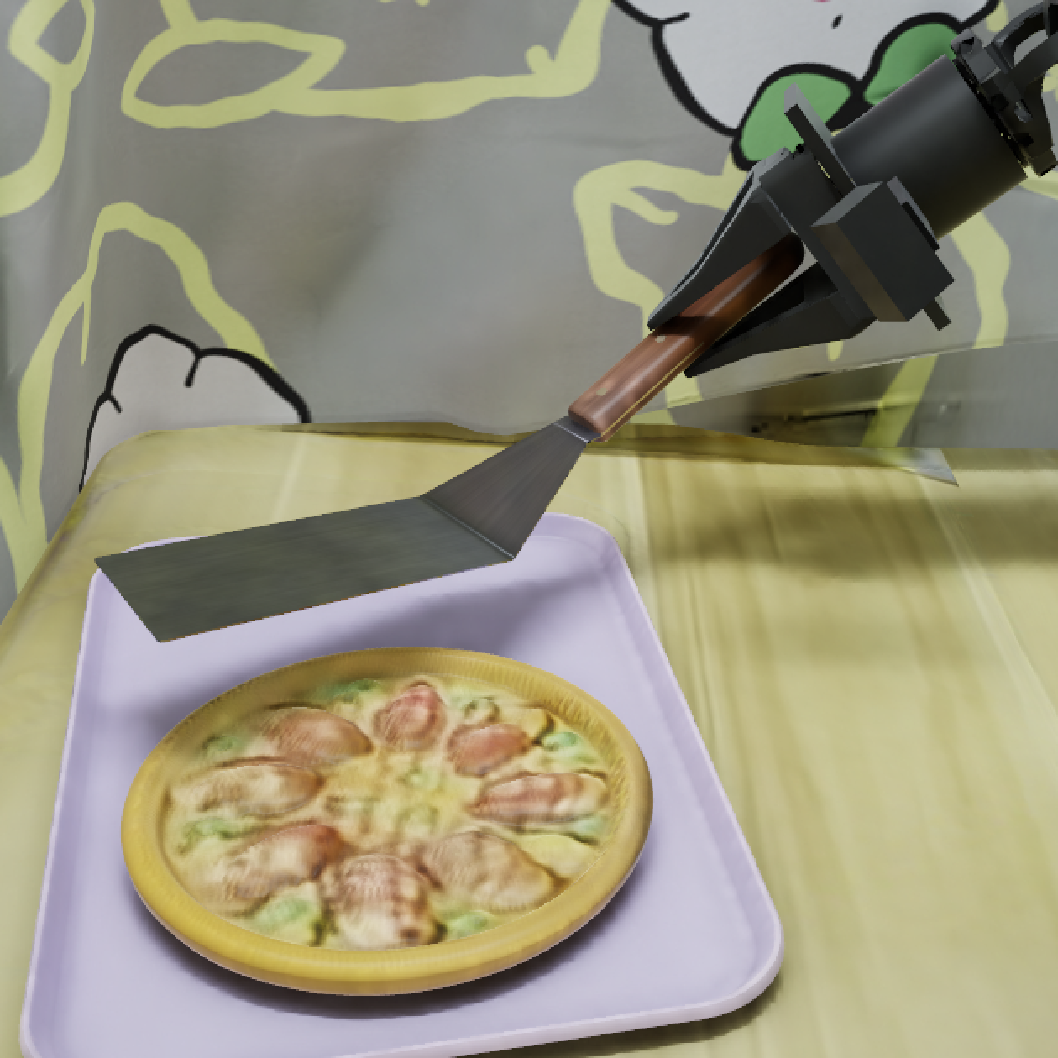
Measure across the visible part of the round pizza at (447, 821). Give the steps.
Real size ≈ 16.7 cm
Edges: (121, 821), (651, 821)
Size in the image = 651 - 121 = 530 px
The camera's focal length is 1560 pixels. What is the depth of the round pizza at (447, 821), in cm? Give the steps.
Depth = focal length * real size / size in the image = 1560 * 16.7 / 530 = 49.2 cm
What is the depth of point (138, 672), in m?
0.595
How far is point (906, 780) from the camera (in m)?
0.562
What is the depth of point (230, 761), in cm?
52.9
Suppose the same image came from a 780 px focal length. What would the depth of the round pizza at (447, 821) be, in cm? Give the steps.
Depth = focal length * real size / size in the image = 780 * 16.7 / 530 = 24.6 cm
